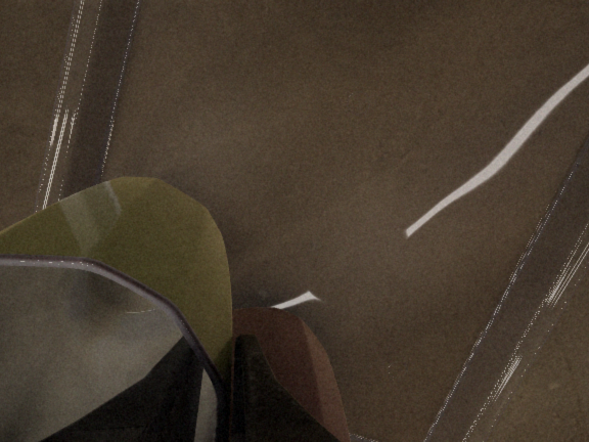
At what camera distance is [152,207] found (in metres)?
0.158

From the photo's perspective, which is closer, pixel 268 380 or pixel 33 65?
pixel 268 380

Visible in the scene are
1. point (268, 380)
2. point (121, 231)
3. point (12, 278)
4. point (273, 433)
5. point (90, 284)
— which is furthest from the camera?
point (90, 284)

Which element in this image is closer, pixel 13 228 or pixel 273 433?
pixel 273 433

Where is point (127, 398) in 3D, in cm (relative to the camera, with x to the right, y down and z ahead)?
(-3.0, 3.2, 9.3)

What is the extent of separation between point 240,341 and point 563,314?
20.5 centimetres

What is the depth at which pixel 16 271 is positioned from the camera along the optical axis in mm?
174

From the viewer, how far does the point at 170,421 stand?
8.8cm

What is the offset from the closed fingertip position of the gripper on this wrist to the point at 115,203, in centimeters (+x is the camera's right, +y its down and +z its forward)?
(-3.1, -3.3, 0.8)

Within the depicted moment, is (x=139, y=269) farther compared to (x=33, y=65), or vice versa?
(x=33, y=65)

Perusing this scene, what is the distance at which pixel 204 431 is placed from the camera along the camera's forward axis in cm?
14.1

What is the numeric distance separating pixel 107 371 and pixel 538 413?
0.232 meters

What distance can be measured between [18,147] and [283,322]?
0.492ft

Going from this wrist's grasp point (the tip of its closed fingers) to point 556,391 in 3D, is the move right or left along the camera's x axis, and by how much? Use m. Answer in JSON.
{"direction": "right", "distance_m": 0.163}

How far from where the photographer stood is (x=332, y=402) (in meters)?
0.206

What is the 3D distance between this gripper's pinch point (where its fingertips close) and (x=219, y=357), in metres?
0.020

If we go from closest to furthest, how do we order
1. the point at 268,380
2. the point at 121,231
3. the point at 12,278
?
the point at 268,380, the point at 121,231, the point at 12,278

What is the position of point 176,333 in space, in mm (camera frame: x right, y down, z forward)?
(-49, 46, 213)

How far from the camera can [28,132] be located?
0.787 feet

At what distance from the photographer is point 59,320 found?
199 mm

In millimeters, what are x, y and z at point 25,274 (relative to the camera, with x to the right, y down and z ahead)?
(-95, 19, 180)

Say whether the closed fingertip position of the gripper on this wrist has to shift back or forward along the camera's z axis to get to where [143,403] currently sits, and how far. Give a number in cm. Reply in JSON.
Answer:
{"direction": "back", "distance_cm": 4.9}

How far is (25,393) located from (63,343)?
0.030 meters

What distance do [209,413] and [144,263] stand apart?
0.172 feet

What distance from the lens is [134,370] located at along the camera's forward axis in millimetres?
197

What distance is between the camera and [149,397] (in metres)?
0.094

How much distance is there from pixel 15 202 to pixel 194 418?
17.4 cm
